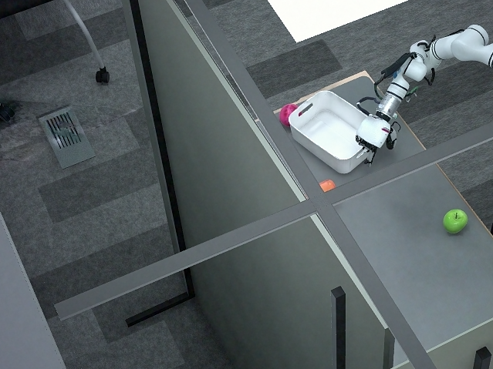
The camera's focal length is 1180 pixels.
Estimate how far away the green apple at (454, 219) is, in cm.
382.3
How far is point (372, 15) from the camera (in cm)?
553.2
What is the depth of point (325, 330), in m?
2.904
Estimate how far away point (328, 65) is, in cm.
534.8
